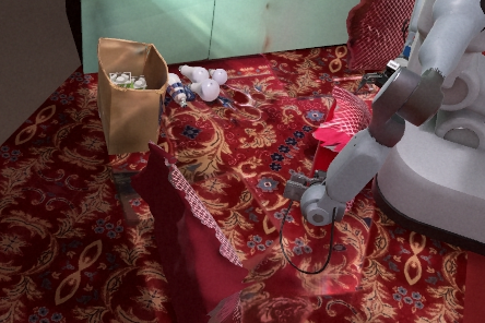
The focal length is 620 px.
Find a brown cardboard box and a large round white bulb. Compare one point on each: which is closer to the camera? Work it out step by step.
Brown cardboard box: at (128, 134), depth: about 200.5 cm
Large round white bulb: at (204, 87), depth: about 225.3 cm
Comparison: 200.5 < 225.3
Answer: brown cardboard box
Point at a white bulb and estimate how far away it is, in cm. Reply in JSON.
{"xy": [181, 93], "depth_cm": 226.0}
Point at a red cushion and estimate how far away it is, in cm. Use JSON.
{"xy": [200, 267], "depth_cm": 133.8}
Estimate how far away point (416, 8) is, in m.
2.13
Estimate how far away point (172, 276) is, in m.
1.56
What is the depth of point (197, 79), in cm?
232.6
